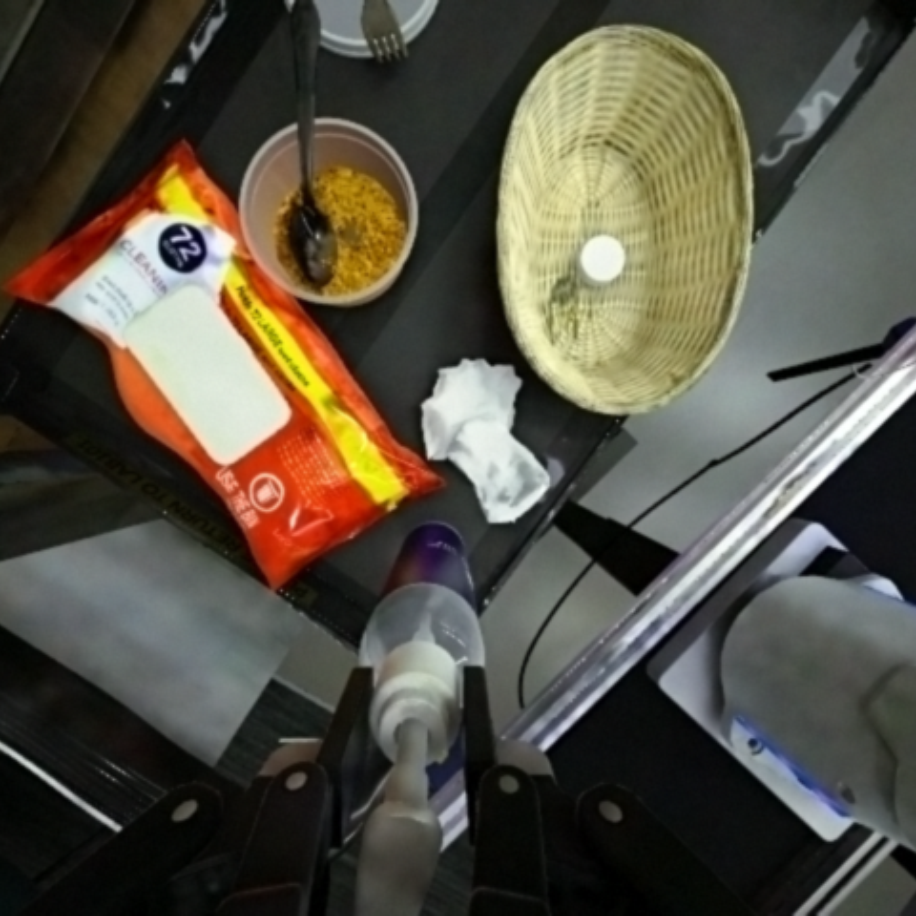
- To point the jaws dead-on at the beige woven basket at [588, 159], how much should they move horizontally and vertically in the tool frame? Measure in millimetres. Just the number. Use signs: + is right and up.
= [116, 295]
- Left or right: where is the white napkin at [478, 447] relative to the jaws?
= right
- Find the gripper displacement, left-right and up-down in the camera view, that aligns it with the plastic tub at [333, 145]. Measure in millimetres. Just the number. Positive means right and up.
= [-69, 286]
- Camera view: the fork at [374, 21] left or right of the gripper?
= left
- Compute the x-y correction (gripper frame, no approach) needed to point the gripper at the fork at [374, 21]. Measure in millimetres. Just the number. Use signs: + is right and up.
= [-42, 382]
